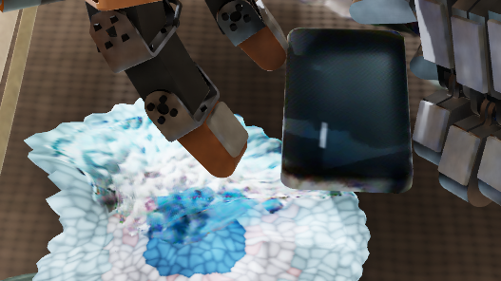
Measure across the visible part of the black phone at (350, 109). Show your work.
Real size ~ 6.5 cm
Edges: (284, 107), (409, 112)
Size in pixels = sqrt((409 - 284)**2 + (112 - 107)**2) = 125 px
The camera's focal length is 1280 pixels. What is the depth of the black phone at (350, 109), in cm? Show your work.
Distance from the camera = focal length * real size / size in pixels = 1280 * 6.5 / 125 = 66.6 cm
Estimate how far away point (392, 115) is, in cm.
65.8
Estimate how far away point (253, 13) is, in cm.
66.5
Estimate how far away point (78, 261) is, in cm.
67.8
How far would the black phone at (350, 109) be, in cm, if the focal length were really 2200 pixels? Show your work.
Distance from the camera = focal length * real size / size in pixels = 2200 * 6.5 / 125 = 114.4 cm
